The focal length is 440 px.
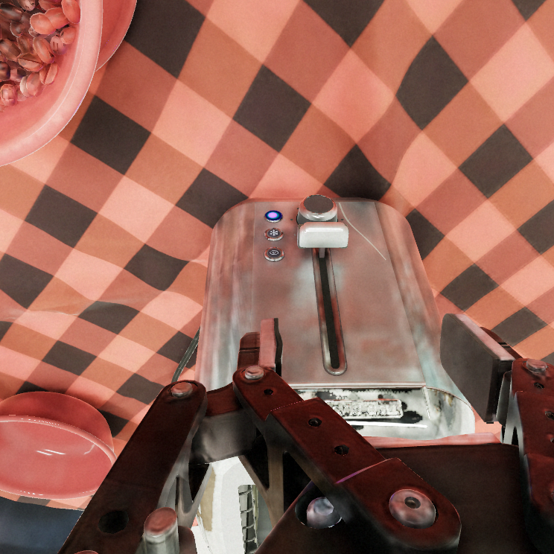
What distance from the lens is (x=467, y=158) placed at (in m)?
0.308

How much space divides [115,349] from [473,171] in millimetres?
354

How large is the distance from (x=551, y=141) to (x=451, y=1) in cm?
12.4

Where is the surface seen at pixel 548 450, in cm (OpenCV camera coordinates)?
(5.0, 3.2, 8.1)

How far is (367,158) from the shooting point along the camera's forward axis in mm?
294

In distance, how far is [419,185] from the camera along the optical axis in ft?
1.054

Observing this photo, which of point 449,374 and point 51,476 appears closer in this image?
point 449,374

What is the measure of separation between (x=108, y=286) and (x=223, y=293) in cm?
16.4

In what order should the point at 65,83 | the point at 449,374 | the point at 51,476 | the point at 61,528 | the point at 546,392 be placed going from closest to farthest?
the point at 546,392 < the point at 449,374 < the point at 65,83 < the point at 51,476 < the point at 61,528

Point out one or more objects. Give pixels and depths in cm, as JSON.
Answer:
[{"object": "red bowl", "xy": [42, 449], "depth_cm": 52.1}]

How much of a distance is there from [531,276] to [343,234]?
0.745ft

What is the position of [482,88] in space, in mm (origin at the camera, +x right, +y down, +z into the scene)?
(132, -122, 277)

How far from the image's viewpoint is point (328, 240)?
0.819ft

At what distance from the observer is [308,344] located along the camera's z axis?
0.218 meters

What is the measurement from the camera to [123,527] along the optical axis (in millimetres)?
78

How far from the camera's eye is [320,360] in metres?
0.212

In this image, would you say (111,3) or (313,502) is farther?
(111,3)

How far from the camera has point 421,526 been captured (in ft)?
0.207
